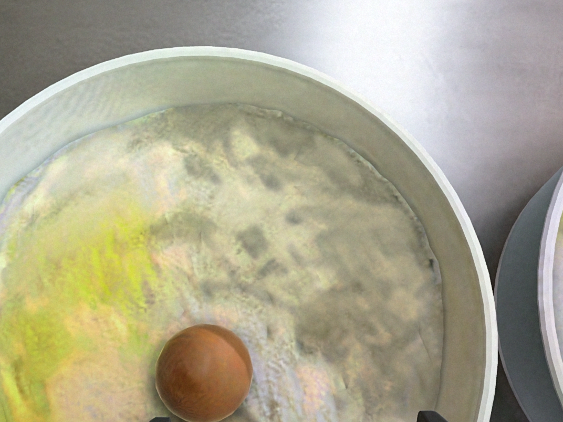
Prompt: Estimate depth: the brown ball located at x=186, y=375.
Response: Relative to the camera, the brown ball located at x=186, y=375 sits at a depth of 6.1in.

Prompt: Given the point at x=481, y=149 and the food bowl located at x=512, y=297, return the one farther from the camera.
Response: Between the point at x=481, y=149 and the food bowl located at x=512, y=297, the object deeper in the scene is the point at x=481, y=149.

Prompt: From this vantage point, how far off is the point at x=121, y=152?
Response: The point at x=121, y=152 sits 7.7in from the camera.

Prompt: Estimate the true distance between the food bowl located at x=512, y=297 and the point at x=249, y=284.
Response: Going straight from the food bowl located at x=512, y=297 to the point at x=249, y=284 covers 3.5in.

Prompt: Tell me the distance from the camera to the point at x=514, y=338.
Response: The range from the camera to the point at x=514, y=338 is 8.0in.

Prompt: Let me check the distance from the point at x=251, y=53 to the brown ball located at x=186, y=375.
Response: The distance from the point at x=251, y=53 to the brown ball located at x=186, y=375 is 3.7in.

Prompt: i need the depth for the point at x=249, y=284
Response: The estimated depth of the point at x=249, y=284 from the camera is 7.6in.

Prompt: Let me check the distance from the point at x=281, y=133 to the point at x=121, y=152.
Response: distance from the point at x=281, y=133 to the point at x=121, y=152 is roughly 2.0in

